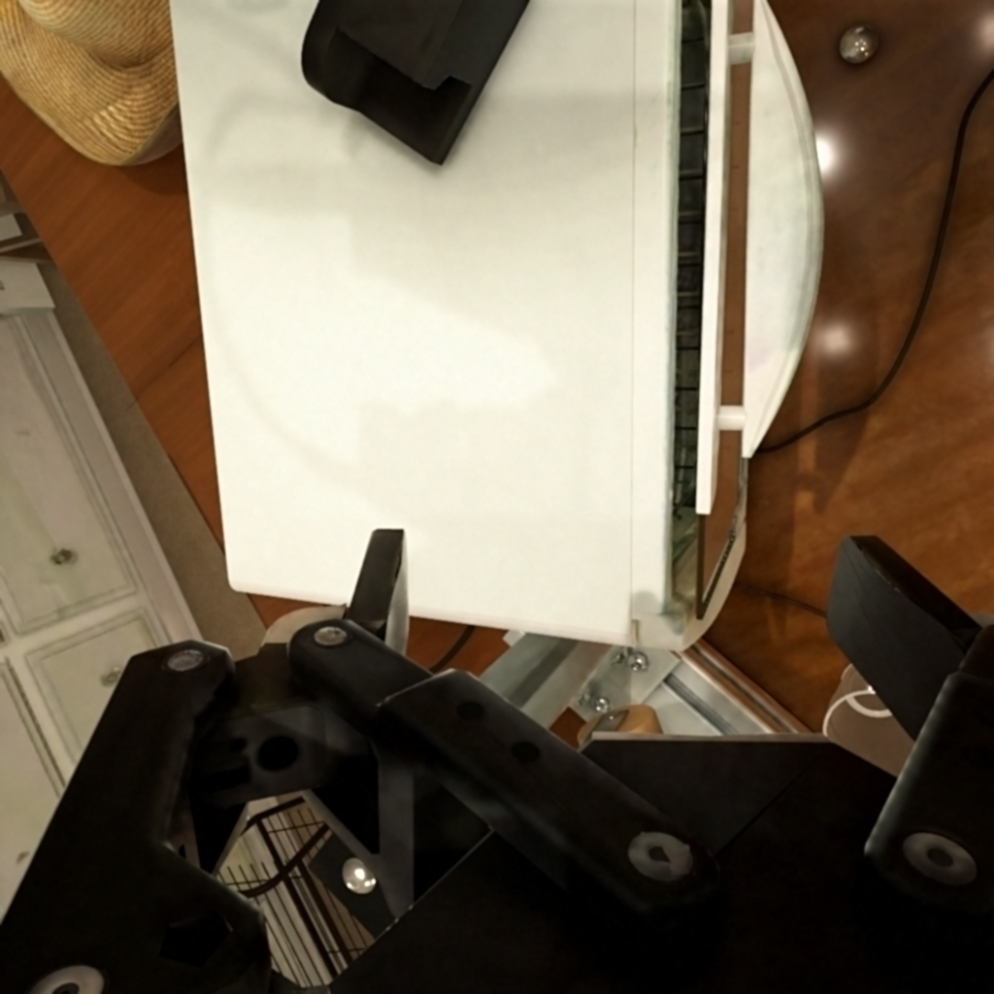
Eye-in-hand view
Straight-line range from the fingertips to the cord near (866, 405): 33.2 cm.
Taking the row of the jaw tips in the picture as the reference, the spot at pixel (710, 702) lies below it.
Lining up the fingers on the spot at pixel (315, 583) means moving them 10.4 cm to the left and 10.2 cm down.
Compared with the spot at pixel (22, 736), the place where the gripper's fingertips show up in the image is higher.
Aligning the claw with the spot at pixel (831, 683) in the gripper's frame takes 18.4 cm to the right and 21.2 cm down.
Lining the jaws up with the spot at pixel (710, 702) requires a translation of 10.9 cm to the right and 21.8 cm down.
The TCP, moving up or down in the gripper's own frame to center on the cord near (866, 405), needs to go 4.4 cm down.
